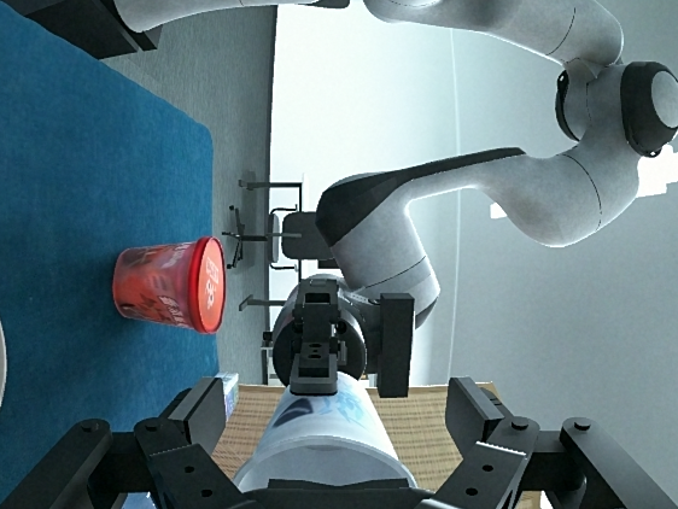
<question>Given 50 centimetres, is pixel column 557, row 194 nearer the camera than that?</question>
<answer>yes</answer>
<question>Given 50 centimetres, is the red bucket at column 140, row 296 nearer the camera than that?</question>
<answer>yes</answer>
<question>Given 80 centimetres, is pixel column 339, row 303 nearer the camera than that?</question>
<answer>yes</answer>
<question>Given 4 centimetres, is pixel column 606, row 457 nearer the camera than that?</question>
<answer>no</answer>
